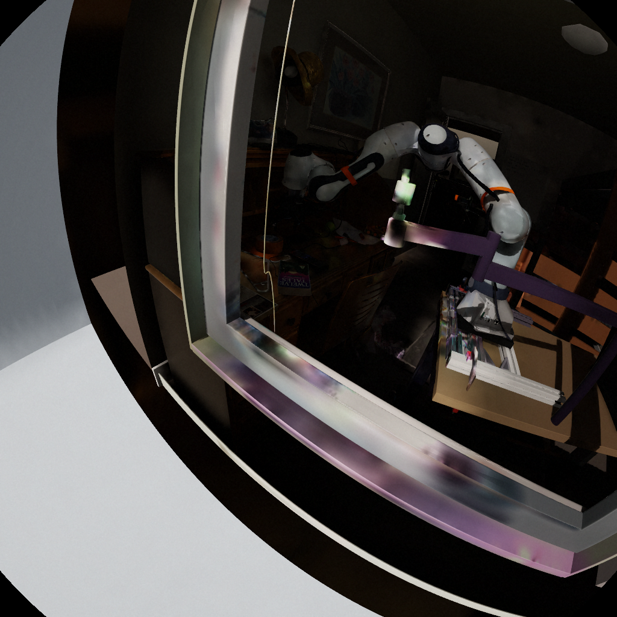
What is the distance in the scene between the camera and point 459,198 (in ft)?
3.840

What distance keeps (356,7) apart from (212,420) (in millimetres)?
2566

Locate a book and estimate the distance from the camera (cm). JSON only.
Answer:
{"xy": [291, 272], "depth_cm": 93.0}

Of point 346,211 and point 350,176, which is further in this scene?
point 346,211

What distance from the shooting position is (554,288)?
1.131 feet

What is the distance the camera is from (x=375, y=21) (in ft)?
3.978

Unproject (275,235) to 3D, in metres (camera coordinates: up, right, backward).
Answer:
(0.311, -0.143, -1.164)

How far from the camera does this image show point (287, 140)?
3.584ft

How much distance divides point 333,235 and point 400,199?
1.098 meters

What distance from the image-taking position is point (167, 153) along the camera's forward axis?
2.078 ft

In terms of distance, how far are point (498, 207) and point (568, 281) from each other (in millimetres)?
1210

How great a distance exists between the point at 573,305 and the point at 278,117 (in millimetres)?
1412

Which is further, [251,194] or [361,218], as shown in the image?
[361,218]

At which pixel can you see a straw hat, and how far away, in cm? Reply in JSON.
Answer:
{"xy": [314, 67], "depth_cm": 79.4}

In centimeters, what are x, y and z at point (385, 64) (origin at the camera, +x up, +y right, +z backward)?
(194.3, 61.3, -156.5)

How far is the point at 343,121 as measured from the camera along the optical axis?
5.070 ft

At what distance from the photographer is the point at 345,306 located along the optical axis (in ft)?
3.279

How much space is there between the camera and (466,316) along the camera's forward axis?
783 millimetres
